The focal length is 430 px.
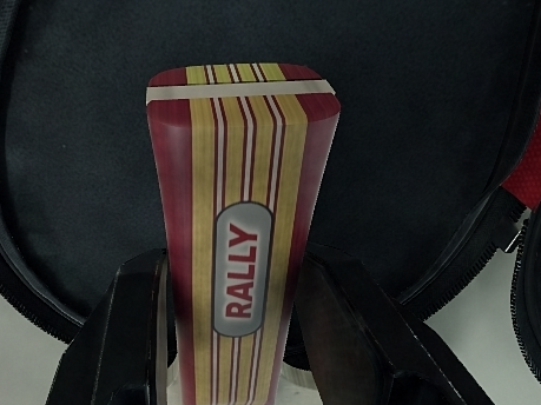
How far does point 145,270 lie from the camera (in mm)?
76

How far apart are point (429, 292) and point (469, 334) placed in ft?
0.158

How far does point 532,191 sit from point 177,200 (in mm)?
118

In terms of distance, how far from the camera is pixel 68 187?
13.2 centimetres

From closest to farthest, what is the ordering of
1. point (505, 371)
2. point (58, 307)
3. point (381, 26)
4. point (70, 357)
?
point (70, 357)
point (381, 26)
point (58, 307)
point (505, 371)

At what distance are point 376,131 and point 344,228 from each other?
39 millimetres

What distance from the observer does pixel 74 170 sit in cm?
12.8

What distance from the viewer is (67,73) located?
0.110 metres

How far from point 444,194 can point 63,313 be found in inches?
5.84

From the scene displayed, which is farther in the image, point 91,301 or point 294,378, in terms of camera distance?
point 91,301

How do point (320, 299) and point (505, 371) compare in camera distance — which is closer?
point (320, 299)

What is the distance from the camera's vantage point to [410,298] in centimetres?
18.2

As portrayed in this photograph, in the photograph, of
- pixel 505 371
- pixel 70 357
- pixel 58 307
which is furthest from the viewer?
pixel 505 371

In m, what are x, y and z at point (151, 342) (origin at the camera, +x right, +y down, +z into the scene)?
(-0.018, 0.020, 0.060)

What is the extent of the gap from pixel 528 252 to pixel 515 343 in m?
0.087

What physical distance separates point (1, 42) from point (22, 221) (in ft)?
0.211

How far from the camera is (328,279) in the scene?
7.6 cm

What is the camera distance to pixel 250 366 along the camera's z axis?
0.098m

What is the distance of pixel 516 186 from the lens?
0.149 meters

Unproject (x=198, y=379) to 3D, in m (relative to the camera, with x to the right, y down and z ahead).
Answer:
(-0.018, 0.041, 0.100)

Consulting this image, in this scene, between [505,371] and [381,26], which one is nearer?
[381,26]

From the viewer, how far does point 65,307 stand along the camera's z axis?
15.8 centimetres

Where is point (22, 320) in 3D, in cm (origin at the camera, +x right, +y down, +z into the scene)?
(-10.7, 5.1, 17.0)
